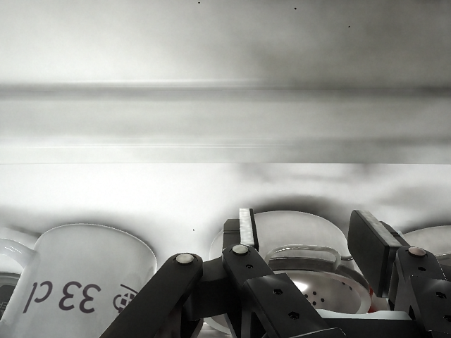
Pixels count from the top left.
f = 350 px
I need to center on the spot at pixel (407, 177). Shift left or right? Right.
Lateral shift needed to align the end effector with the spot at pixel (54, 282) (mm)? Left 127 mm.
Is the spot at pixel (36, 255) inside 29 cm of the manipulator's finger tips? Yes.
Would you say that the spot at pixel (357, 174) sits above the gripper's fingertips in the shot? Yes.
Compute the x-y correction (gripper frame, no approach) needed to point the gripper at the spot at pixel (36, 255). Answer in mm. Left 147 mm / down 34 mm.
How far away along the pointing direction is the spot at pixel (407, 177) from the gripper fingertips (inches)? Around 0.9 in.
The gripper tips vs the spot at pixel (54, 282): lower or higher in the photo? Higher.
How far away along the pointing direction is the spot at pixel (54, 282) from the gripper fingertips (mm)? Around 8 mm.
